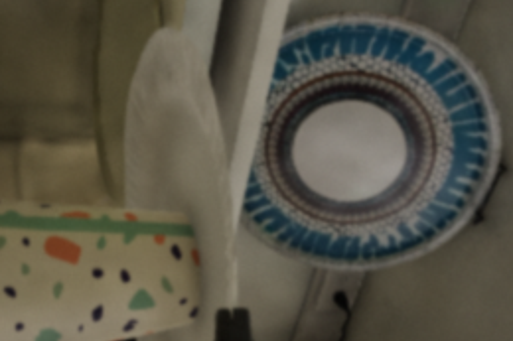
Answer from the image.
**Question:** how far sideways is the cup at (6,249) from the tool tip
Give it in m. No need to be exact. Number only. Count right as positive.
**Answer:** -0.10

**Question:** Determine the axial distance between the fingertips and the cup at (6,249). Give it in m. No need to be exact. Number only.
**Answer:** 0.05

